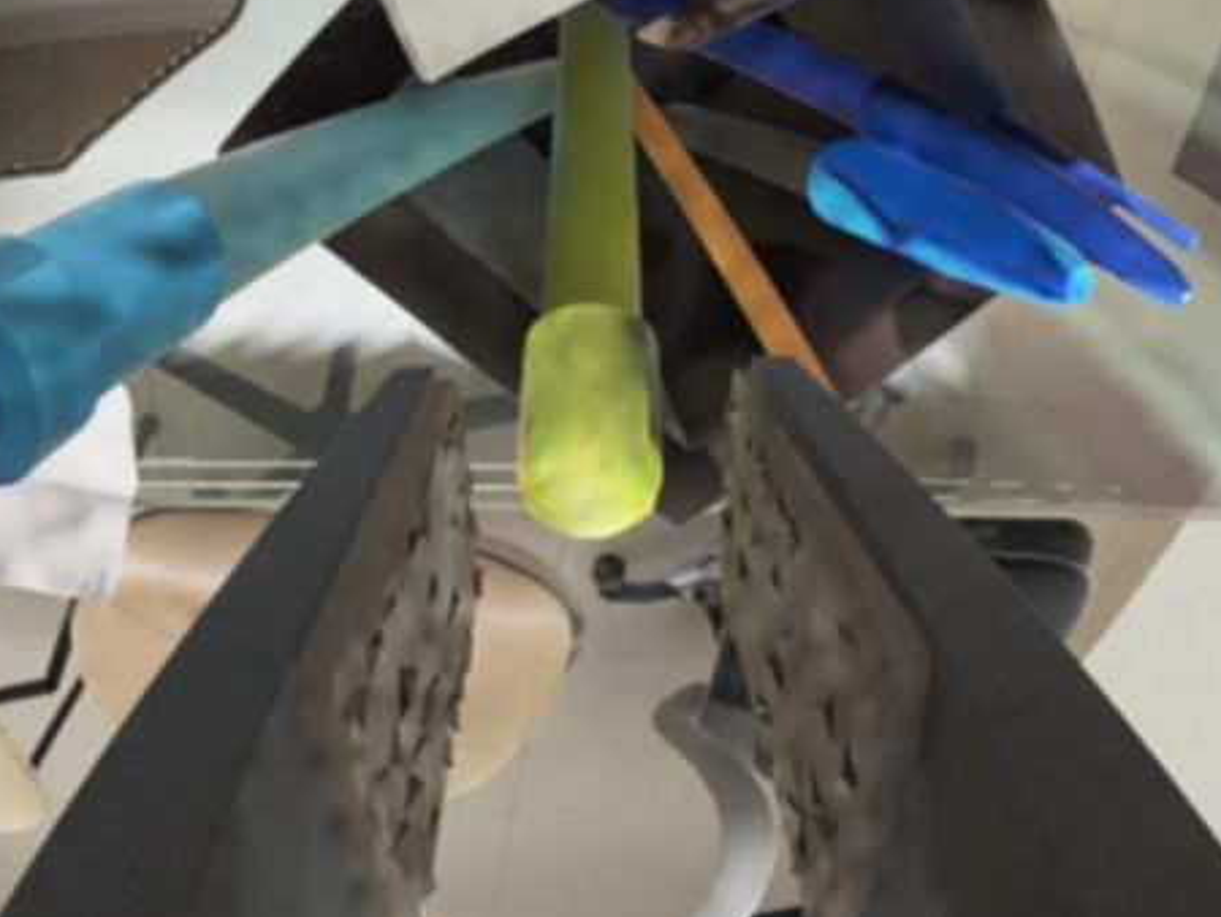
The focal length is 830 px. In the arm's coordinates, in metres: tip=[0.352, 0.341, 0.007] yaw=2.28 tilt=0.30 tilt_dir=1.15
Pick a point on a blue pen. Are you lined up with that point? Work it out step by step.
Blue pen: at (796, 69)
Spot straight below the gripper: (572, 386)
Gap right in the image ≈ 0.034 m
Gap up in the image ≈ 0.030 m
Image right, in the arm's axes = (cos(yaw), sin(yaw)) = (cos(2.28), sin(2.28)) = (-0.651, 0.759)
Image up, in the arm's axes = (-sin(yaw), cos(yaw)) = (-0.759, -0.651)
Move = gap right × image right + gap up × image up = 0.034 × (-0.651, 0.759) + 0.030 × (-0.759, -0.651) = (-0.045, 0.006) m
New position = tip + move = (0.352, 0.341) + (-0.045, 0.006) = (0.307, 0.347) m
Distance to move = √((-0.045)² + 0.006²) = 0.045 m
Lined up (within 0.02 m)? 0.045 ≥ 0.02, so no
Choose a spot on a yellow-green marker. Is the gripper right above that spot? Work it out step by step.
Yellow-green marker: at (584, 180)
Spot straight below the gripper: (572, 386)
Gap right in the image ≈ 0.004 m
Gap up in the image ≈ 0.019 m
Image right, in the arm's axes = (cos(yaw), sin(yaw)) = (cos(2.28), sin(2.28)) = (-0.651, 0.759)
Image up, in the arm's axes = (-sin(yaw), cos(yaw)) = (-0.759, -0.651)
Move = gap right × image right + gap up × image up = 0.004 × (-0.651, 0.759) + 0.019 × (-0.759, -0.651) = (-0.017, -0.009) m
New position = tip + move = (0.352, 0.341) + (-0.017, -0.009) = (0.335, 0.332) m
Distance to move = √((-0.017)² + (-0.009)²) = 0.019 m
Lined up (within 0.02 m)? 0.019 < 0.02, so yes
